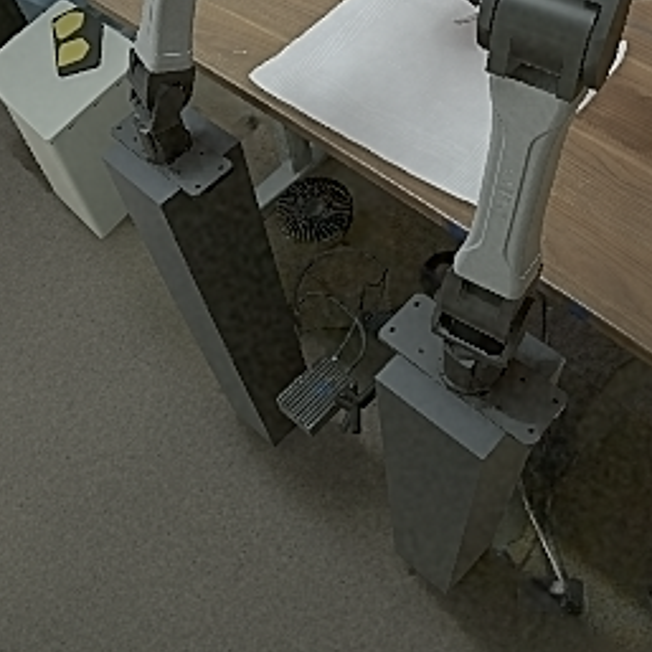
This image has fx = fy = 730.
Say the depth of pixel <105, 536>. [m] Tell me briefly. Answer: Looks like 1.57 m.
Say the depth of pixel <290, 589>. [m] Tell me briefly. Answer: Looks like 1.48 m.
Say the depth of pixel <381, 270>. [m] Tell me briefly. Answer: Looks like 1.84 m.
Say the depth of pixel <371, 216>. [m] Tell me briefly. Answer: Looks like 1.94 m.
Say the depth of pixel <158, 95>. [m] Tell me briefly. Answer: Looks like 0.83 m.
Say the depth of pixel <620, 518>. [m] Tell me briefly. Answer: Looks like 1.46 m.
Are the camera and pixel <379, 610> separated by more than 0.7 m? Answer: Yes
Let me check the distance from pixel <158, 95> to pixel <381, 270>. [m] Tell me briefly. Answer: roughly 1.08 m
